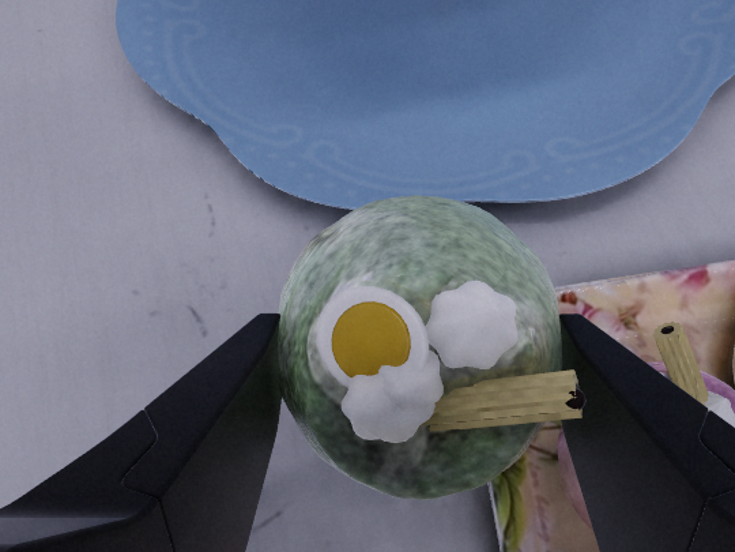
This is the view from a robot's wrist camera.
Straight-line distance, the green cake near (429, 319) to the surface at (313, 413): one inch.
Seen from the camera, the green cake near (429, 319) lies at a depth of four inches.
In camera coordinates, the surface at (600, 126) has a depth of nine inches.
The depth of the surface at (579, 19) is ten inches.
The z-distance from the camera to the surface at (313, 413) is four inches.
